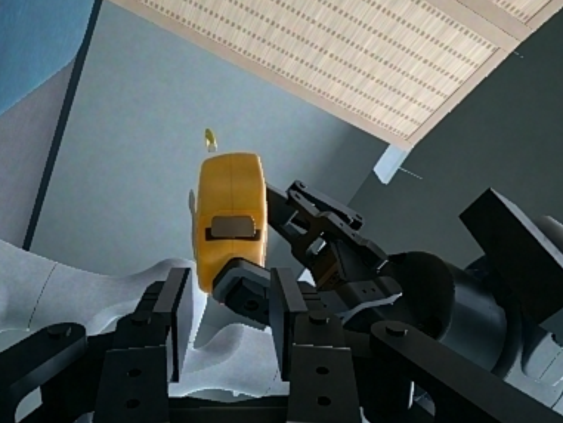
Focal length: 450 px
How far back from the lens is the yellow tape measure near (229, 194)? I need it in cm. 18.5
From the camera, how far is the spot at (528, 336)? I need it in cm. 24.9
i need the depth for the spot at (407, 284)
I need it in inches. 10.4
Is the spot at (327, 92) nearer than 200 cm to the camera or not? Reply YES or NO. YES
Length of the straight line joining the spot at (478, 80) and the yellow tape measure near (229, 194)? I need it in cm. 134.3
